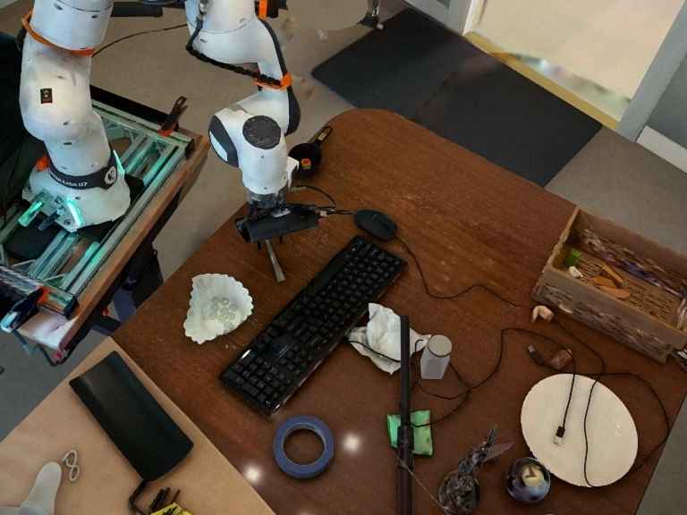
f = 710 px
Query: Distance between the blue tape roll at pixel [301, 474] and the black keyboard at pixel [345, 284] please
Give it in feet. Leave out the unit.
Result: 1.4
Query: Less than 10 ft between the lens and the black keyboard at pixel [345, 284]? Answer yes or no.
Result: Yes.
Query: I need to know which is nearer the camera, point [528, 229] or the long black rod at pixel [404, 352].
Result: long black rod at pixel [404, 352]
Query: Who's closer to the camera, the blue tape roll at pixel [301, 474] or point [37, 237]?
Result: blue tape roll at pixel [301, 474]
Query: Which of the two, point [148, 194] or the black rectangular slab at pixel [107, 400], is further from the camera?
Result: point [148, 194]
Query: distance camera point [487, 412]
Give it in feet. Leave out the unit.
Result: 4.5
